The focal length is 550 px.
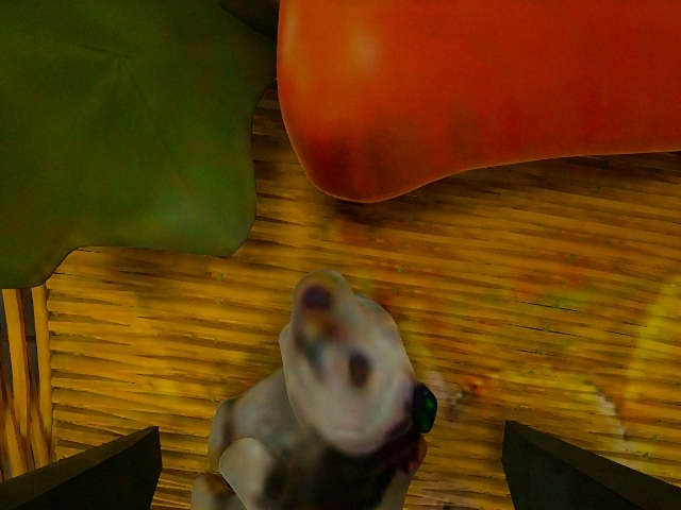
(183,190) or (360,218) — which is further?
(360,218)

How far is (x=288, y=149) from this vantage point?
0.106 m

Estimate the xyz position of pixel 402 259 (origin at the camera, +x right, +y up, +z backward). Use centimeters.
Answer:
(1.3, -0.1, -11.4)

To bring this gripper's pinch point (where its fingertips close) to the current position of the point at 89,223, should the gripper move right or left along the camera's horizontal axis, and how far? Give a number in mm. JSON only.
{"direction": "left", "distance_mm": 33}

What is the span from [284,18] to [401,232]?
0.059 m

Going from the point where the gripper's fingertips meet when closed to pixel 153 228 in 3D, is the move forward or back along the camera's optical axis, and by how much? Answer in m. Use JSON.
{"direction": "back", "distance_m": 0.039}

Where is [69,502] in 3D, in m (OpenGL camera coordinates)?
(-0.040, -0.036, -0.081)

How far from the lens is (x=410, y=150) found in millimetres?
68

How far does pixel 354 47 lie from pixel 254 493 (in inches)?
3.02

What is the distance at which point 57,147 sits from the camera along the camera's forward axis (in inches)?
2.94

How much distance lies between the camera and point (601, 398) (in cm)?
13.0

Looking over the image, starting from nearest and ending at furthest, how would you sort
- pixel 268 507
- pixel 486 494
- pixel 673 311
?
pixel 268 507 → pixel 673 311 → pixel 486 494

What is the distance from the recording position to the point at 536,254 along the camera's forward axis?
116 mm

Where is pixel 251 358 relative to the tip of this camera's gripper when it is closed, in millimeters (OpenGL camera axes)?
(-18, 15, -6)

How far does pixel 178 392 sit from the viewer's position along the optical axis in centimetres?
12.9

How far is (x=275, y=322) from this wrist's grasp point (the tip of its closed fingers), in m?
0.027

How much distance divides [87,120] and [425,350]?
0.270 feet

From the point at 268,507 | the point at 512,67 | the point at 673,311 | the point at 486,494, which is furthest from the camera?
the point at 486,494

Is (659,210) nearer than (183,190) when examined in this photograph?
No

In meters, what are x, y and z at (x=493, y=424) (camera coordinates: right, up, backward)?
(0.037, -0.041, -0.133)

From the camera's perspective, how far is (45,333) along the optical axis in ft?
0.394

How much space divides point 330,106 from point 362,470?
0.219 ft

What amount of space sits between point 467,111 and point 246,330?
76mm

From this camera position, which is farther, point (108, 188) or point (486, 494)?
point (486, 494)

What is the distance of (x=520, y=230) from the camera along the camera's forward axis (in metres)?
0.113

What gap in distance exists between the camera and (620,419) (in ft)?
0.433
